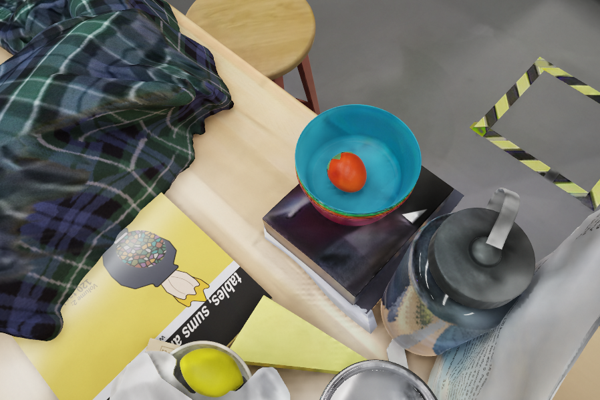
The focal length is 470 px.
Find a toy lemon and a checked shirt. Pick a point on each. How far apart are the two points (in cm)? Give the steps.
Toy lemon: at (203, 378), depth ≈ 36.8 cm
Checked shirt: at (98, 100), depth ≈ 48.3 cm
Difference across the image ≈ 27.2 cm
Depth difference = 48.3 − 36.8 = 11.5 cm
Distance = √(difference across the image² + depth difference²) = √(27.2² + 11.5²) = 29.5 cm
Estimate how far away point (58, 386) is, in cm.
48.7
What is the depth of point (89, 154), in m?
0.507
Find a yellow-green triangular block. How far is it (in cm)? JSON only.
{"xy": [267, 326], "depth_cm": 47.6}
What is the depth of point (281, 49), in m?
1.112
